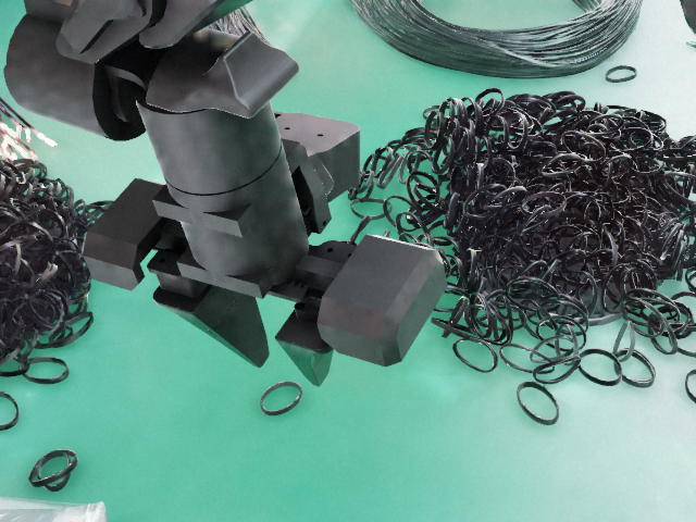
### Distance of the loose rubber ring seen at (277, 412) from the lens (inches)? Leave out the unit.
27.9

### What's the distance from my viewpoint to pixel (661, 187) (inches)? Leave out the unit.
33.3

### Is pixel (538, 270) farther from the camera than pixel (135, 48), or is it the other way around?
pixel (538, 270)

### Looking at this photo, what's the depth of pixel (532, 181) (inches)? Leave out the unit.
32.6

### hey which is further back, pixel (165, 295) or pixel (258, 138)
pixel (165, 295)

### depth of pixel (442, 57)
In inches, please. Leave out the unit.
42.4

